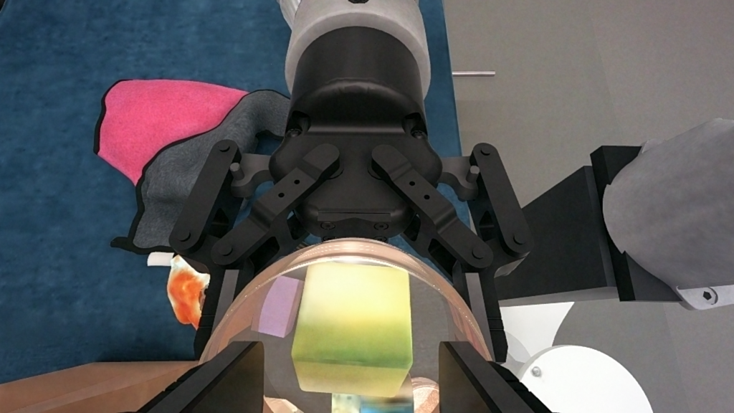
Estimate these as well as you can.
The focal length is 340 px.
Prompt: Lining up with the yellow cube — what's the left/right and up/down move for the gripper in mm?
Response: 3 mm to the left and 4 mm up.

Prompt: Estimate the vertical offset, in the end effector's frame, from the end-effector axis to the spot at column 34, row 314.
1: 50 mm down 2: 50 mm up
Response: 1

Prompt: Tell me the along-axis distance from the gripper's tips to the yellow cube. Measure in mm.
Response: 16 mm.

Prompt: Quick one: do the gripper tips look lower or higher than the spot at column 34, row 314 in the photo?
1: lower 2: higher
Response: 1

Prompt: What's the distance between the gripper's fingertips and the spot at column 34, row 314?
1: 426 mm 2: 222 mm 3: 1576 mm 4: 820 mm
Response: 1

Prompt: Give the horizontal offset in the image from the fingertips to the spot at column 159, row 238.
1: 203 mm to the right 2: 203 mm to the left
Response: 2

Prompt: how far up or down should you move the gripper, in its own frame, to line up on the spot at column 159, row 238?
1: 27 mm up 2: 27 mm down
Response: 1

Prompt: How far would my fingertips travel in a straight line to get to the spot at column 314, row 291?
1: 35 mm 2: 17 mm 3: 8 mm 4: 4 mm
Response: 1

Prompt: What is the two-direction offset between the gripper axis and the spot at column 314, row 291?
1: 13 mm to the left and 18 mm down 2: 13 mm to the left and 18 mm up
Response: 2

